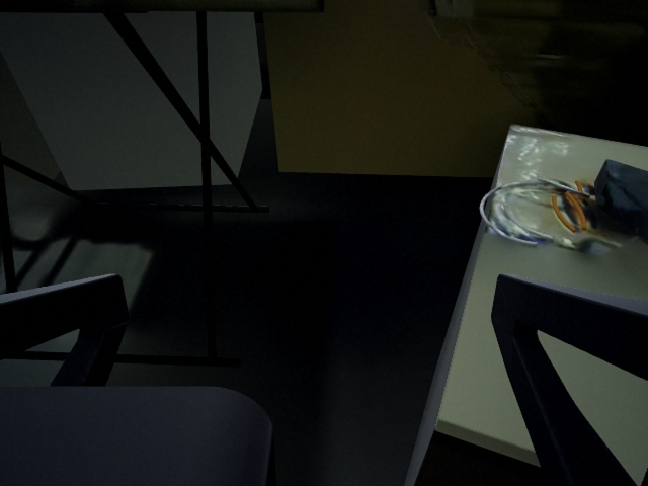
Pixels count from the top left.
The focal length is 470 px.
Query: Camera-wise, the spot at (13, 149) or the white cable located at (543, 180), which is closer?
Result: The white cable located at (543, 180)
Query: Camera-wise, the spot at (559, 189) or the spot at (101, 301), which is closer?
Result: The spot at (101, 301)
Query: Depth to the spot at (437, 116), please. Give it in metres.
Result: 1.32 metres
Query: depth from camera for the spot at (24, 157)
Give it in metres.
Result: 1.38 metres
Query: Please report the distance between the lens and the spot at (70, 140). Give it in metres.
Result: 1.30 metres
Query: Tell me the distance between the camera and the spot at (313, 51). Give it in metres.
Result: 1.20 metres
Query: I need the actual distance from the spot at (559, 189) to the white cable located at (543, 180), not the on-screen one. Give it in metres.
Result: 0.02 metres
